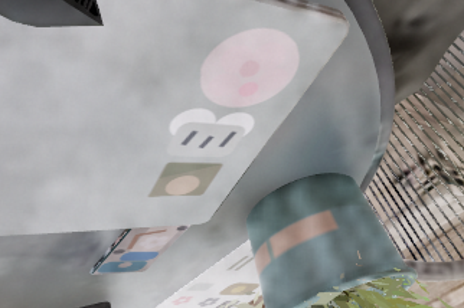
the green plant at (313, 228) side relative to gripper (left/right)	Right
gripper tip distance to the point at (205, 138)	13.0 centimetres
the green plant along-axis offset from the jaw tips	24.6 centimetres
